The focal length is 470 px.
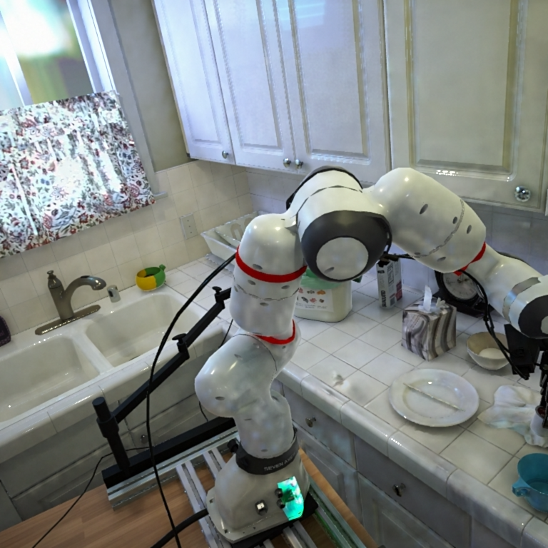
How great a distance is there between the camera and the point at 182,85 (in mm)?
1889

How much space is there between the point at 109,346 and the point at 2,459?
0.687 m

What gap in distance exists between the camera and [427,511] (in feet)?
3.552

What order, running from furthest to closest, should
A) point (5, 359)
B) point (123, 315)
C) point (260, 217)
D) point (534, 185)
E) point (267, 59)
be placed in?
point (123, 315), point (5, 359), point (267, 59), point (534, 185), point (260, 217)

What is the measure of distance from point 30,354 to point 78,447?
1.614 ft

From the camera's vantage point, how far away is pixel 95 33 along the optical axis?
1.795 metres

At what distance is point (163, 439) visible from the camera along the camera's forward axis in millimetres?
1661

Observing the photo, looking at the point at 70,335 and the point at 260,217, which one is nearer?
the point at 260,217

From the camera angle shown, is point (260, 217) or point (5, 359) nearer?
point (260, 217)

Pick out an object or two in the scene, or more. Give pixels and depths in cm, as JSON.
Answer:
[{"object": "sugar carton", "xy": [387, 267], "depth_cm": 152.4}, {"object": "coffee pod", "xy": [539, 414], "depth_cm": 92.3}, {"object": "door", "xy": [247, 103], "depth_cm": 156.5}, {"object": "striped tissue box", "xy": [424, 339], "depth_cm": 129.1}, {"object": "white plate", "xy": [465, 392], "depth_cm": 115.4}]

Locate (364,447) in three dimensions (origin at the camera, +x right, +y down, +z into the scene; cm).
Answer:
(23.3, 44.8, 120.1)

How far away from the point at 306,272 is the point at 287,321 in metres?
0.725

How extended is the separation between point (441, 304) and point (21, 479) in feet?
4.374

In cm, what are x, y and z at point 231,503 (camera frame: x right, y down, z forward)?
(-8.3, 45.0, 91.4)

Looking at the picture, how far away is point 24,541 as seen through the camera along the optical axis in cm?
104.6

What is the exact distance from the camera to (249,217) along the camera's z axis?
2.322 meters

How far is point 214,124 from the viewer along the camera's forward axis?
1792 mm

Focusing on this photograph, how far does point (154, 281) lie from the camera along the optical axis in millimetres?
2004
